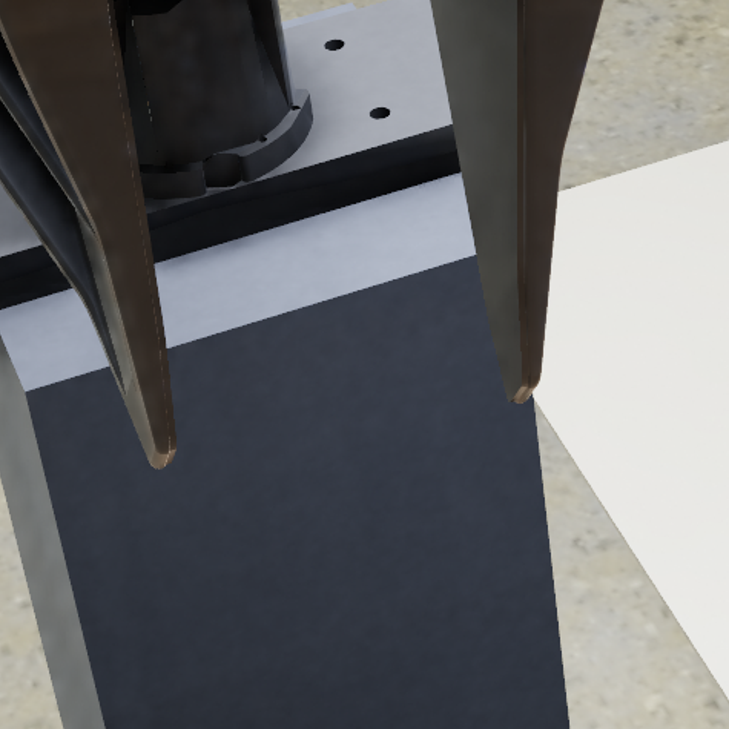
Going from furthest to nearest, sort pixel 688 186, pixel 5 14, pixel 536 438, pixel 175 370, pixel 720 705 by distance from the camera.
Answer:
pixel 688 186, pixel 720 705, pixel 536 438, pixel 175 370, pixel 5 14

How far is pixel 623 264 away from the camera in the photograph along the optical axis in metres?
2.274

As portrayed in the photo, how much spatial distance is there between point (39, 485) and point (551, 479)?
4.107 ft

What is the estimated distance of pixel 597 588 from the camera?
6.610 feet

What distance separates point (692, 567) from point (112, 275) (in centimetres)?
158.9

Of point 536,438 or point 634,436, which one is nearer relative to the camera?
point 536,438

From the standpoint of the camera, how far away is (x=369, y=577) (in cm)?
90.3

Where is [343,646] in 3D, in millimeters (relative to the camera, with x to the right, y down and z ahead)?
(-6, 83, 915)

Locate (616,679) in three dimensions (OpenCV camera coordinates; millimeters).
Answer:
(157, 196, 1948)

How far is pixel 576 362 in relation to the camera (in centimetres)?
219.2

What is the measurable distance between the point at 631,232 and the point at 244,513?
145.5cm

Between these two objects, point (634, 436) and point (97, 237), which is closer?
point (97, 237)

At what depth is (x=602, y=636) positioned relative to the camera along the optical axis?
6.495ft

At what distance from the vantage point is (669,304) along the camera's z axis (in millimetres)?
2231

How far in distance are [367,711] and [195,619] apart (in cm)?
7.3

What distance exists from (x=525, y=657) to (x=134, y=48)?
0.232 meters

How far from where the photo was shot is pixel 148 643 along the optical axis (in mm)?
889

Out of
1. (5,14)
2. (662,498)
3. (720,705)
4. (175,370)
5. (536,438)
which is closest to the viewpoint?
(5,14)

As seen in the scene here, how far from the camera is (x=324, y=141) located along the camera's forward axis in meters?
0.867

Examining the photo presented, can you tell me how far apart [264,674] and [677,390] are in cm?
126.9

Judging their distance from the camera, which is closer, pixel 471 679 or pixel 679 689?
pixel 471 679

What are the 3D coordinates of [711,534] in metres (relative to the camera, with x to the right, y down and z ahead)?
(0.226, 0.111, 2.035)

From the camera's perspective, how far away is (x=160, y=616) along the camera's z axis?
88.5cm
